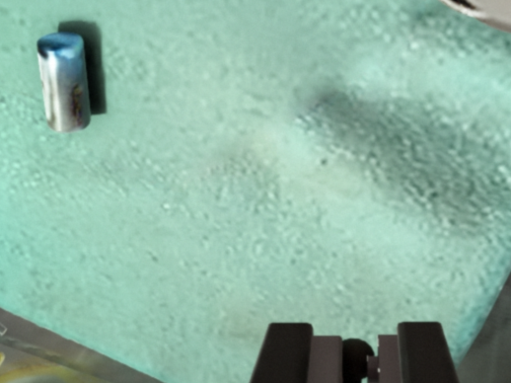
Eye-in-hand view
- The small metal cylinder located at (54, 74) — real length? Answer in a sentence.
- The overall length of the small metal cylinder located at (54, 74) works out to 2.9 cm.
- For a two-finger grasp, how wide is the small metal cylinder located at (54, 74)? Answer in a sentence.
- To grasp the small metal cylinder located at (54, 74), the gripper must open about 1.2 cm.
